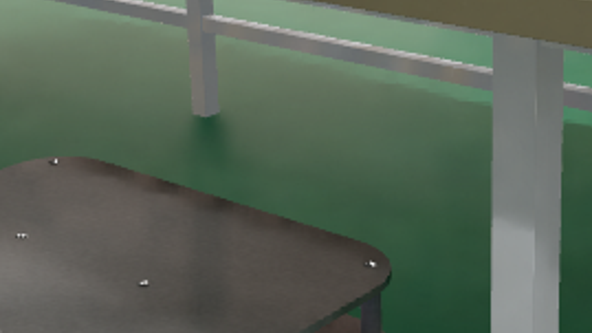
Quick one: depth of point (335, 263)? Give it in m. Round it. 1.3 m, roughly.
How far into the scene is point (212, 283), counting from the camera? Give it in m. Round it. It's 1.2 m away.
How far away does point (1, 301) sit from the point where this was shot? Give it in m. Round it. It's 1.2 m away.
